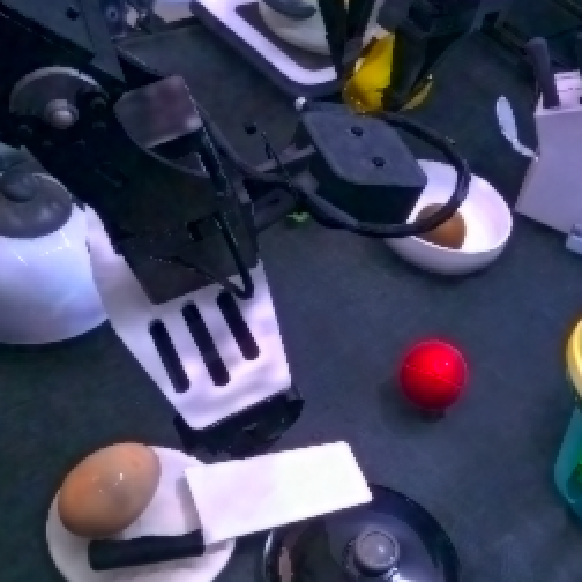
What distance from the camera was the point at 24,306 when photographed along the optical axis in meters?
0.524

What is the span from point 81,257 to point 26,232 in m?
0.034

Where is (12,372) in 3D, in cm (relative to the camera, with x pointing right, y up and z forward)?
(-16.8, -5.2, 53.8)

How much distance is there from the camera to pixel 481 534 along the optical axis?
0.511 meters

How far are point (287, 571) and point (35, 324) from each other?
214 mm

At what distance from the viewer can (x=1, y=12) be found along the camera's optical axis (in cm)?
23.5

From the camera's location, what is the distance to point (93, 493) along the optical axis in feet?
1.437

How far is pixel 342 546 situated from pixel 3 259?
0.258 meters

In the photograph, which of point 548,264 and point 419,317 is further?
point 548,264

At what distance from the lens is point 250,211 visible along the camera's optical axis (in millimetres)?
334

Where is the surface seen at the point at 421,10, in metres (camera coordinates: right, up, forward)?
(0.079, 0.167, 0.512)

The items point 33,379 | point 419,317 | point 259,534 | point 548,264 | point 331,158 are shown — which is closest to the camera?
point 331,158

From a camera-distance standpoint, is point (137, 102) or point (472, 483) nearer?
point (137, 102)

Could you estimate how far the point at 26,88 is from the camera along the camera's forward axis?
0.820 ft

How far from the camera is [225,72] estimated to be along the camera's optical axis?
32.07 inches

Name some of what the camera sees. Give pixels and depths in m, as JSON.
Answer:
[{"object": "kettle lid", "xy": [15, 199], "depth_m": 0.523}, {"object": "egg", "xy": [116, 472], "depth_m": 0.446}, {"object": "toy cleaver", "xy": [329, 467], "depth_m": 0.506}, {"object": "toy knife block", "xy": [576, 202], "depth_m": 0.718}]

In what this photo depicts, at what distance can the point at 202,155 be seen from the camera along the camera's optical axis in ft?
0.986

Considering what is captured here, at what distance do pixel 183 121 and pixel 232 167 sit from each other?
4.9cm
